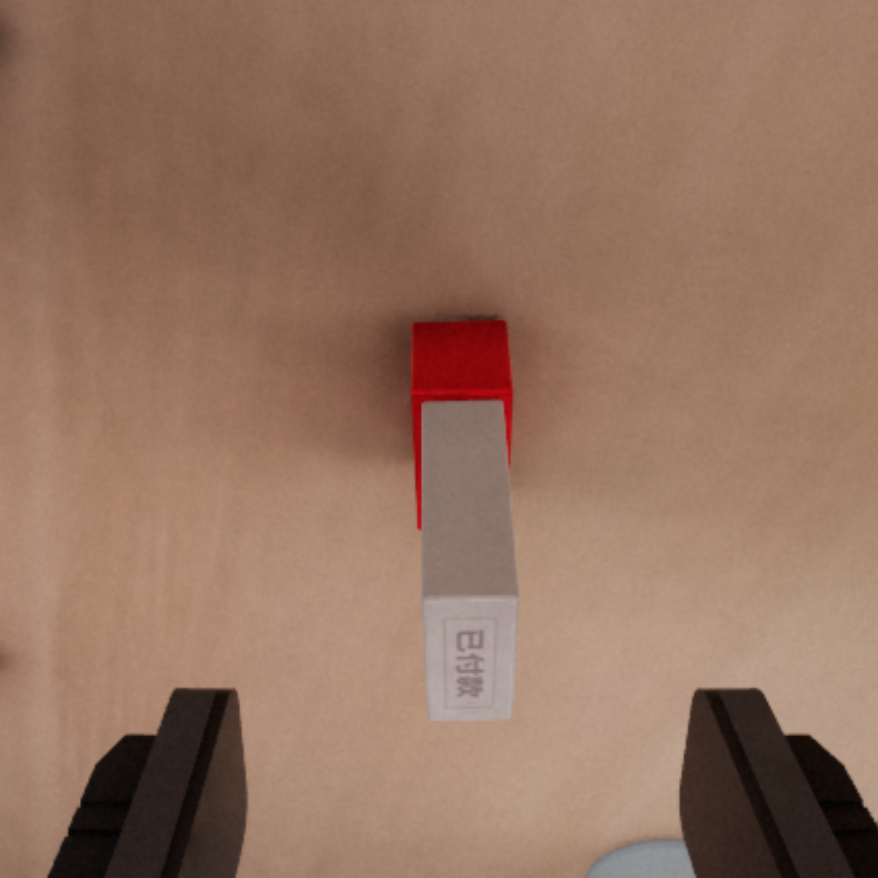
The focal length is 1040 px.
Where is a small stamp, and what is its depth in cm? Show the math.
Position in the image: (463, 385)
Opposite edges: (460, 320), (472, 720)
Size in the image = √((472 − 460)² + (720 − 320)²) = 400 px
True size ≈ 7.4 cm
Depth = focal length × true size ÷ size in the image = 1040 × 7.4 ÷ 400 = 19.2 cm
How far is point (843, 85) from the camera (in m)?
0.17
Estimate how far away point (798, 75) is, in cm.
16.7
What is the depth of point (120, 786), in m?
0.11
